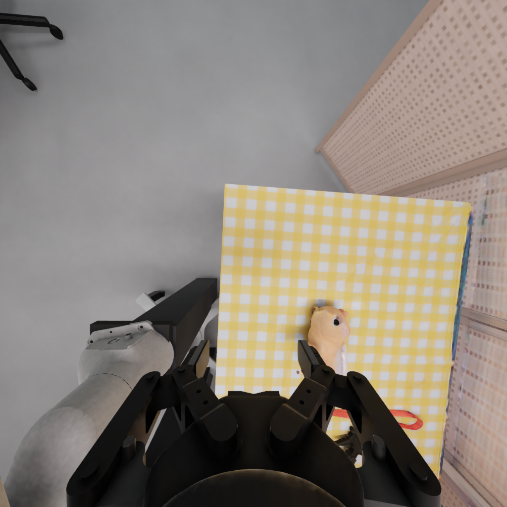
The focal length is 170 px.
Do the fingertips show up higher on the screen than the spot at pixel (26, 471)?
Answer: Yes.
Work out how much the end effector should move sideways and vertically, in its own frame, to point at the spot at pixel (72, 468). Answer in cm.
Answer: Go 23.4 cm left and 18.6 cm down.
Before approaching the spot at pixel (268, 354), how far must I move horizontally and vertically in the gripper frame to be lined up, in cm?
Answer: You'd move 4.4 cm right and 21.2 cm down.
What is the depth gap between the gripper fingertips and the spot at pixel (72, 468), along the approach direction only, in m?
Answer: Close to 0.044 m.
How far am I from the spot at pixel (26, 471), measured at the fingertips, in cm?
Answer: Distance is 34.3 cm.
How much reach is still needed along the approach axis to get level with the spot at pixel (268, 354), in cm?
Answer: Something like 31.9 cm.
